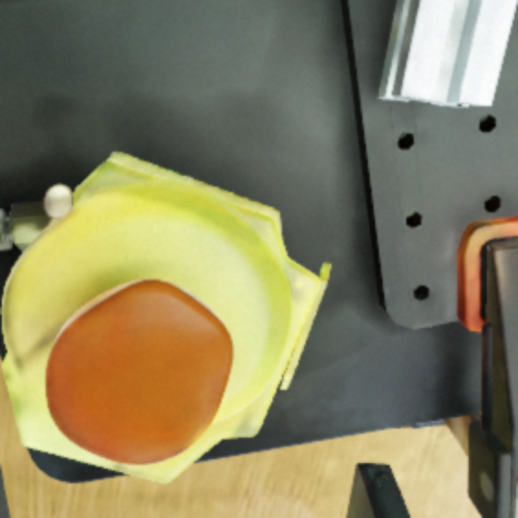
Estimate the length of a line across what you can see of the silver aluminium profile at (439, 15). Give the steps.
Physical span: about 3.3 cm
Edges: (395, 7), (510, 30)
Span in pixels = sqrt((510 - 395)^2 + (30 - 7)^2) = 117 px
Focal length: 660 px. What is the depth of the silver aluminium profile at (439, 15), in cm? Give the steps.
Depth = focal length * physical span / span in pixels = 660 * 3.3 / 117 = 18.6 cm
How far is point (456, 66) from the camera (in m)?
0.185
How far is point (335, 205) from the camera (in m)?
0.228
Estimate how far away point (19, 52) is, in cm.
21.4
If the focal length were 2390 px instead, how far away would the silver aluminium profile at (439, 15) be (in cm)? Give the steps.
Depth = focal length * physical span / span in pixels = 2390 * 3.3 / 117 = 67.4 cm
